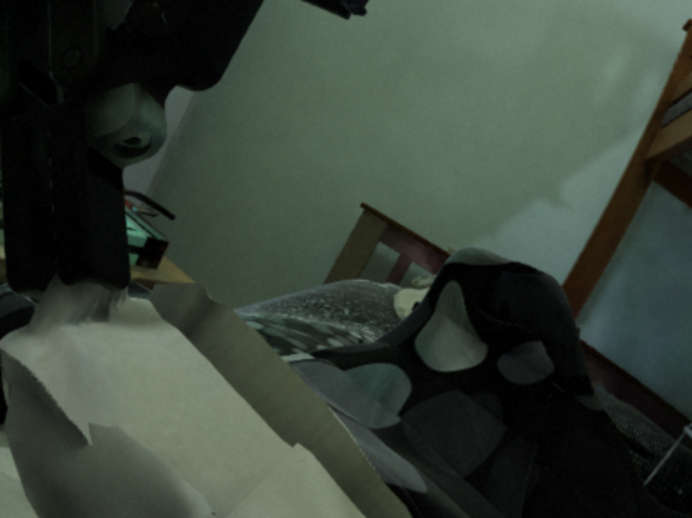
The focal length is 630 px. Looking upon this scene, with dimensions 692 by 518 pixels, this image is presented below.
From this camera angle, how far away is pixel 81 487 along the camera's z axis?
0.326 ft

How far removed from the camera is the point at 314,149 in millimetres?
1874

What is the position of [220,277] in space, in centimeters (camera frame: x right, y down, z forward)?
(-39.2, 5.8, 194.5)

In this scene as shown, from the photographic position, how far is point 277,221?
190.3 cm

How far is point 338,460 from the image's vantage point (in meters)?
0.177

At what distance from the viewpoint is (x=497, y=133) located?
176.5 centimetres

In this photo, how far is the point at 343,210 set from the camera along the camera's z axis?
1.862 metres

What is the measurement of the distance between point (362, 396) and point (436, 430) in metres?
0.075

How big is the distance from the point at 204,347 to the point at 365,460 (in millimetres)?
58

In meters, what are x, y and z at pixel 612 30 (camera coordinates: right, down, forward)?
(0.810, -0.670, 1.683)

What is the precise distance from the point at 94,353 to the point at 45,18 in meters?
0.089

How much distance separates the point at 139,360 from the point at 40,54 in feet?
0.254

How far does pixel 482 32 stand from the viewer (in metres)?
1.761

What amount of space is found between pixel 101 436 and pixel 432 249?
1.572 meters

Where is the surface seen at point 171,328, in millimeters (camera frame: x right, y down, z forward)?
(-43, 17, 150)

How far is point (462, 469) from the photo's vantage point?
52.1cm

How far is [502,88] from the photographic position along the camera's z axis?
1.757 metres
